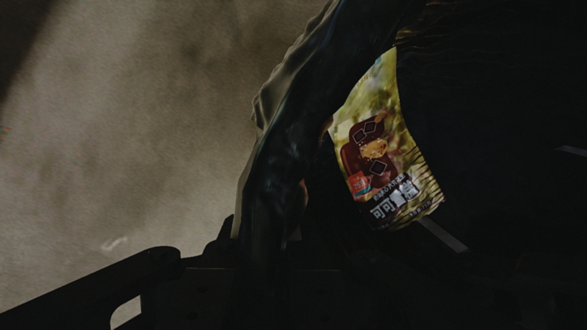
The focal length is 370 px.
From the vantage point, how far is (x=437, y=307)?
0.085 metres

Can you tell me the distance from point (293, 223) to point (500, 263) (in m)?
0.079

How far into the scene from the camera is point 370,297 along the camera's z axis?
0.103m

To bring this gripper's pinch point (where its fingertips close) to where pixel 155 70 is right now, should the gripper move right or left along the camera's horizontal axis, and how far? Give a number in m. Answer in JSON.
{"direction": "left", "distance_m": 0.141}

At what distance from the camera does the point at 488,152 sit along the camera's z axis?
324 mm

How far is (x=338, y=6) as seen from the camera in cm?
9.2

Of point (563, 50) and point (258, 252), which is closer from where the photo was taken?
point (258, 252)

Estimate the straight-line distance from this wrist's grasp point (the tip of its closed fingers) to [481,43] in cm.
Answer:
19.7

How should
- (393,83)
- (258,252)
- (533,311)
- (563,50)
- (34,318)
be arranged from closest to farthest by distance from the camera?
(34,318) → (258,252) → (533,311) → (563,50) → (393,83)

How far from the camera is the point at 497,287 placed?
132mm

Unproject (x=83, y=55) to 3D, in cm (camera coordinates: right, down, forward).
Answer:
(-21.7, -11.4, 38.3)

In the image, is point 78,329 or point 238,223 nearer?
point 78,329

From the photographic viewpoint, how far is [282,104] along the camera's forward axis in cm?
9.4

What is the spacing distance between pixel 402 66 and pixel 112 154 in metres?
0.324

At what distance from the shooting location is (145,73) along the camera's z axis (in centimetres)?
39.9

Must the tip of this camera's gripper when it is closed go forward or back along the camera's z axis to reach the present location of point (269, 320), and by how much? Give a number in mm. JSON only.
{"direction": "back", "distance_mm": 68}

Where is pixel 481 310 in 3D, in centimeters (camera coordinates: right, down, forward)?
(4.3, 3.4, 8.5)

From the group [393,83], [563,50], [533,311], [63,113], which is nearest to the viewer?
[533,311]

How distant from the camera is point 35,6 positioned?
1.195 feet

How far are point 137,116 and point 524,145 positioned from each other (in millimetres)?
378

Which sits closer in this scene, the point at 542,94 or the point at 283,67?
the point at 283,67

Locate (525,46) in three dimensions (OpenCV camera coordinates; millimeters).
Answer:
(139, -71, 221)

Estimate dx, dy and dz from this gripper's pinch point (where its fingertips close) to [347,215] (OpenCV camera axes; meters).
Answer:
(0.066, 0.026, 0.238)

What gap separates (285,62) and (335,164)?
0.893 feet

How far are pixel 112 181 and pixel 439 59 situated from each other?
361mm

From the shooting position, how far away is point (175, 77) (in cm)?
40.6

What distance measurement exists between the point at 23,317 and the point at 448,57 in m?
0.293
